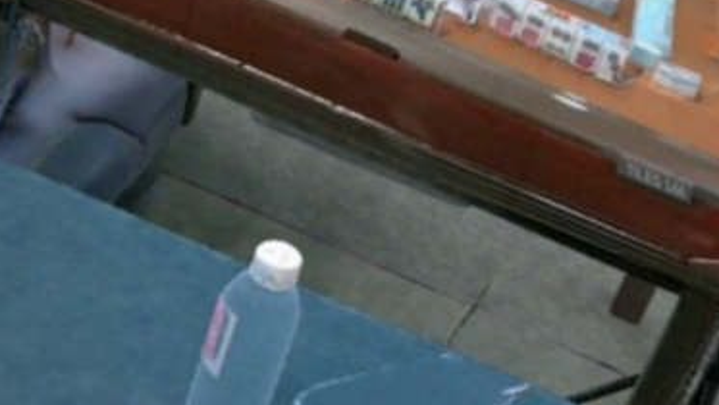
Please determine how far apart the clear water bottle at [230, 384] and the mahjong tiles at [423, 16] are. Report lengths in mm.
777 millimeters
Distance of the mahjong tiles at [423, 16] from the lens? Report lengths in mm.
1714 millimeters
So which is further, the point at [47, 351] or the point at [671, 288]?
The point at [671, 288]
the camera and the clear water bottle at [230, 384] less than 2500 millimeters apart?
Yep
Estimate the true distance between the point at [438, 24] and the point at [299, 31]. Report lengths in mm.
155 millimeters
